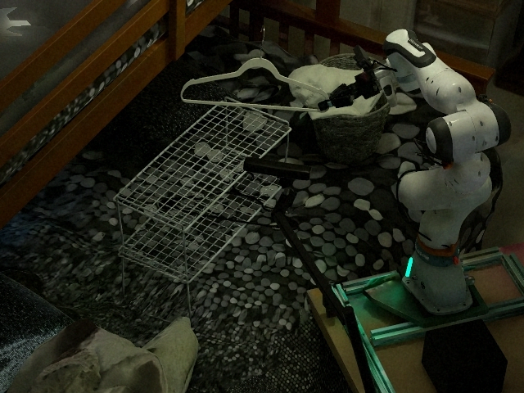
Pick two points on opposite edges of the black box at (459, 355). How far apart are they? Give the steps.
Physical span ≈ 23.2 cm
Opposite edges: (422, 355), (504, 355)
Apparent span = 504 - 422 = 82 px
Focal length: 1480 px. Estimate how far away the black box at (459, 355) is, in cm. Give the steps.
Distance from the camera = focal length · physical span / apparent span = 1480 · 23.2 / 82 = 418.7 cm
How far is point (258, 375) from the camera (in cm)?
409.9
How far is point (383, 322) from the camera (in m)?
4.21
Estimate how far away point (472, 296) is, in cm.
420.3
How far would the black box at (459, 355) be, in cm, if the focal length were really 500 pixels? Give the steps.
Distance from the camera = focal length · physical span / apparent span = 500 · 23.2 / 82 = 141.5 cm
